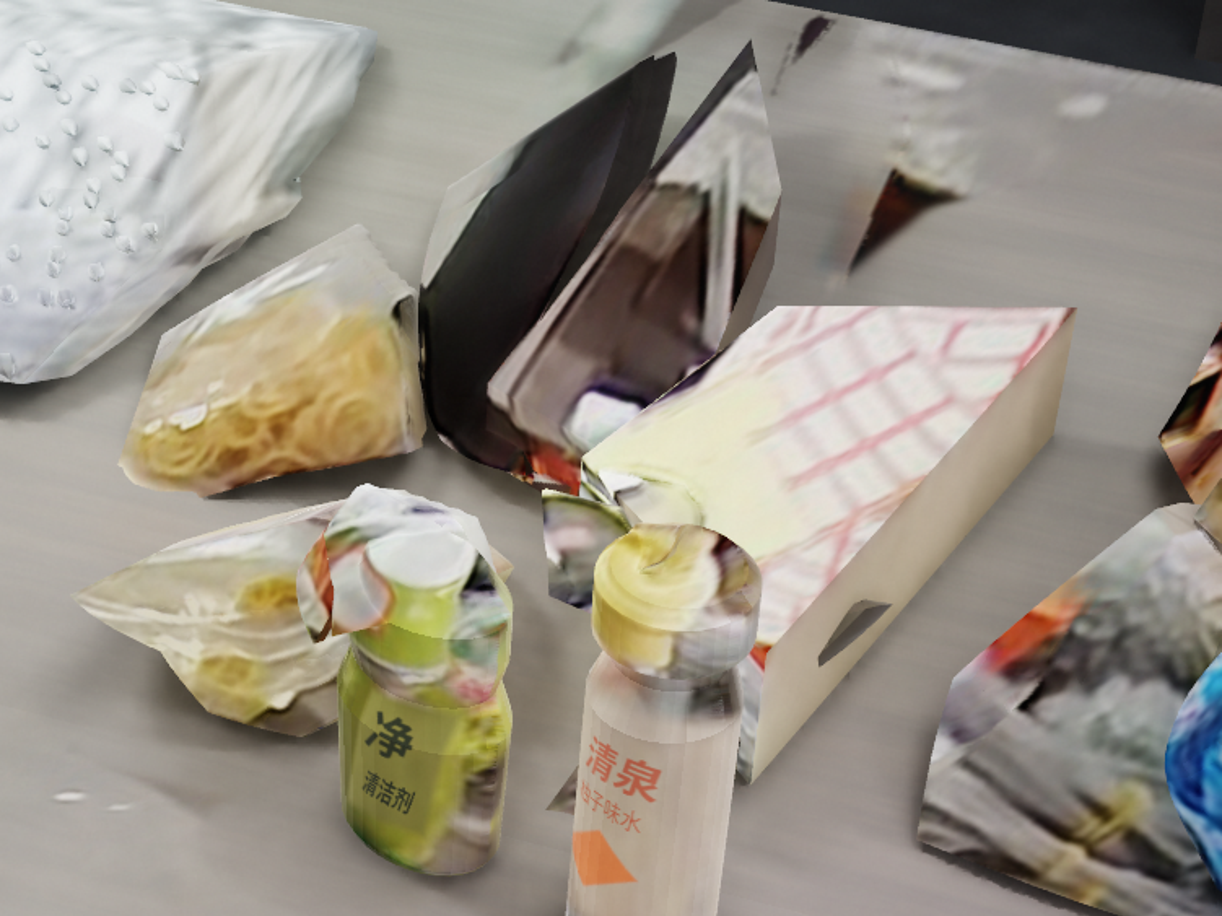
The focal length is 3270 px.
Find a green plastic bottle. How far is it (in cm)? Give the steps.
Pixel: (435, 672)
Edges: (338, 726), (512, 726)
Span in the image = 512 - 338 = 174 px
Physical span ≈ 7.6 cm
Distance from the camera = focal length * physical span / span in the image = 3270 * 7.6 / 174 = 142.8 cm
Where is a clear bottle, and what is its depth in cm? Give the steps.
Pixel: (645, 846)
Edges: (574, 815), (727, 832)
Span in the image = sqrt((727 - 574)^2 + (832 - 815)^2) = 154 px
Physical span ≈ 6.2 cm
Distance from the camera = focal length * physical span / span in the image = 3270 * 6.2 / 154 = 131.6 cm
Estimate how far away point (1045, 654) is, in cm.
145.6
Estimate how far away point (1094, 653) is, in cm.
145.1
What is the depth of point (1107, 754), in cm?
142.3
